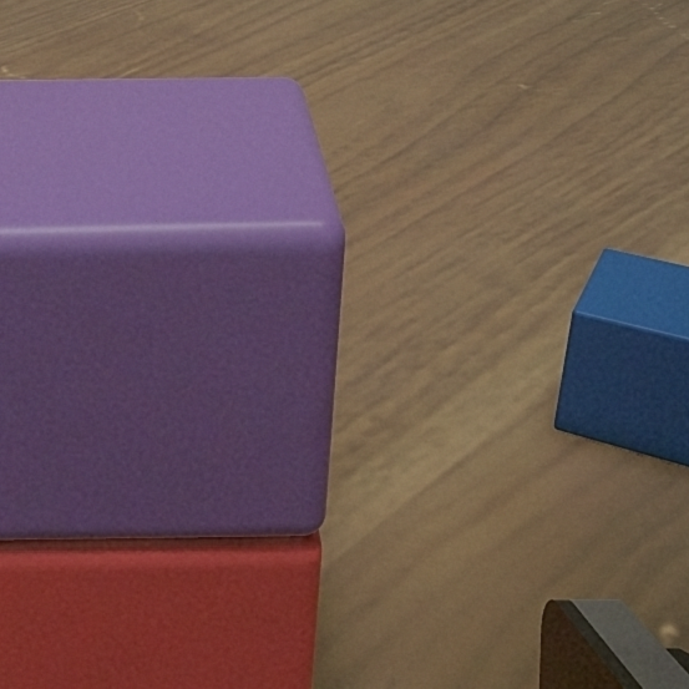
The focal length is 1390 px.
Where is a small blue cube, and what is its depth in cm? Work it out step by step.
Location: (642, 351)
Endpoints: (625, 449), (668, 261)
Size in the image = √((668 - 625)² + (449 - 261)²) = 193 px
Physical size ≈ 3.4 cm
Distance = focal length × physical size / size in the image = 1390 × 3.4 / 193 = 24.5 cm
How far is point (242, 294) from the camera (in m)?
0.143
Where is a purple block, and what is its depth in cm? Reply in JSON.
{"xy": [181, 353], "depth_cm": 14.6}
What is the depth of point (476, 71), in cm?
39.4
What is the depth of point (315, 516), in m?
0.157
